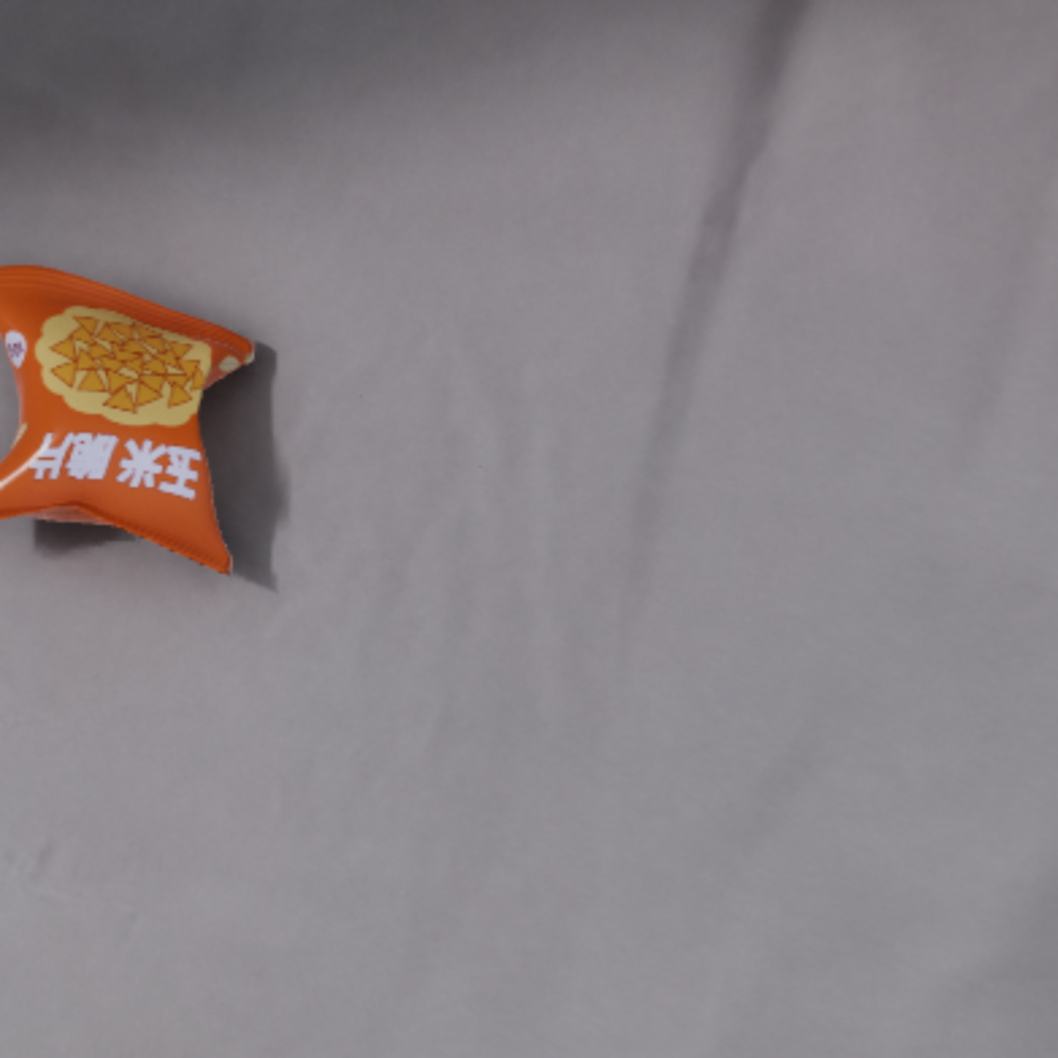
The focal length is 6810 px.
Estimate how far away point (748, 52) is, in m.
2.193
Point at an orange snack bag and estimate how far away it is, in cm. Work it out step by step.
Pixel: (142, 439)
Edges: (94, 524), (119, 289)
Apparent size = sqrt((119 - 94)**2 + (524 - 289)**2) = 236 px
Actual size ~ 7.6 cm
Depth = focal length * actual size / apparent size = 6810 * 7.6 / 236 = 219.3 cm
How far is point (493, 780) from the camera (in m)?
2.110
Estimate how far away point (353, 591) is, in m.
2.133
